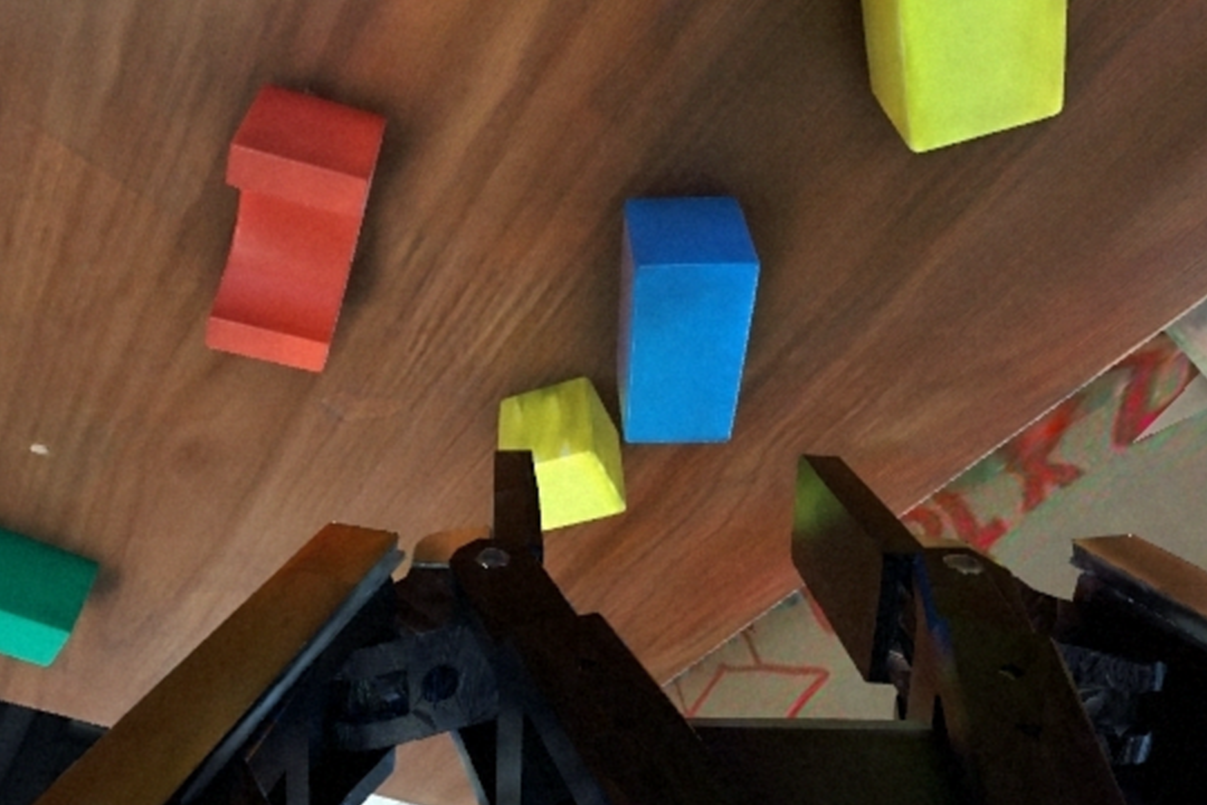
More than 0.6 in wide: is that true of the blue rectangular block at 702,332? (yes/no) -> Yes.
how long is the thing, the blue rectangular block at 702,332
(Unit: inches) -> 2.6
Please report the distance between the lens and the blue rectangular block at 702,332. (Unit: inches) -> 8.4
